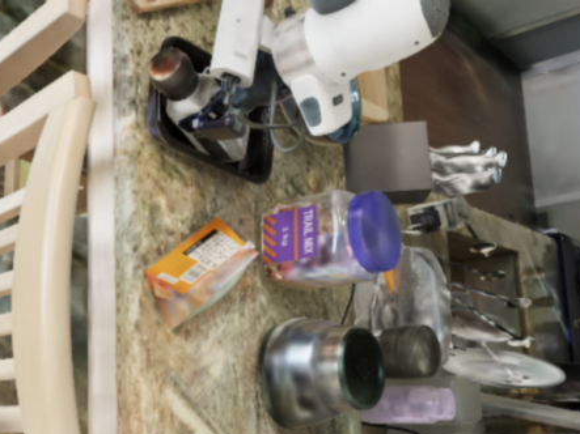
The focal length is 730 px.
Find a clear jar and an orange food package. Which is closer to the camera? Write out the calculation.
Clear jar: pixel (287, 234), depth ≈ 103.1 cm
Orange food package: pixel (194, 281), depth ≈ 89.7 cm
Comparison: 89.7 < 103.1
Answer: orange food package
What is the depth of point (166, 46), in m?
0.907
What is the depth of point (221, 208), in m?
1.013
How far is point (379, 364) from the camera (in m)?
1.058
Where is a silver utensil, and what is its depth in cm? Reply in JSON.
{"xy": [473, 165], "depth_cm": 133.9}
